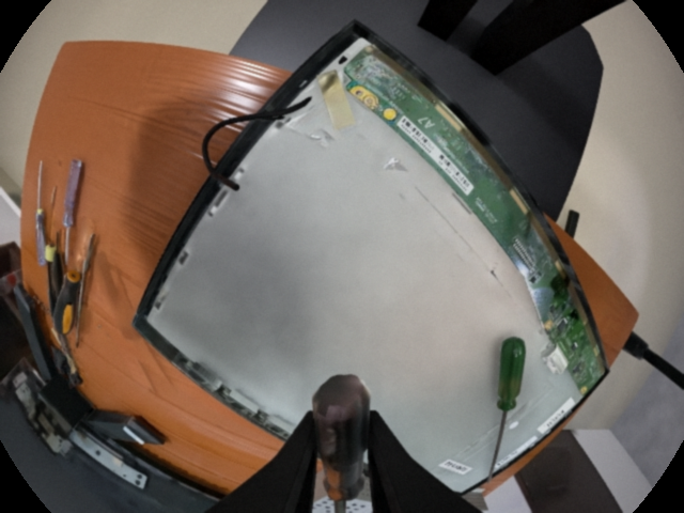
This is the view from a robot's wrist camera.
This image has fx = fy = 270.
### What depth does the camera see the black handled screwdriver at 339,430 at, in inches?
About 2.9 in.

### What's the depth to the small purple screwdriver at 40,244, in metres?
About 0.139 m.

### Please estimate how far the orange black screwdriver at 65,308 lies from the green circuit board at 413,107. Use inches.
About 11.8 in.

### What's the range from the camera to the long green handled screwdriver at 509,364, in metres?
About 0.135 m.

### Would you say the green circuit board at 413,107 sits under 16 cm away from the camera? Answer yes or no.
Yes.

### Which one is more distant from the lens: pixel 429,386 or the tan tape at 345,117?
Pixel 429,386.

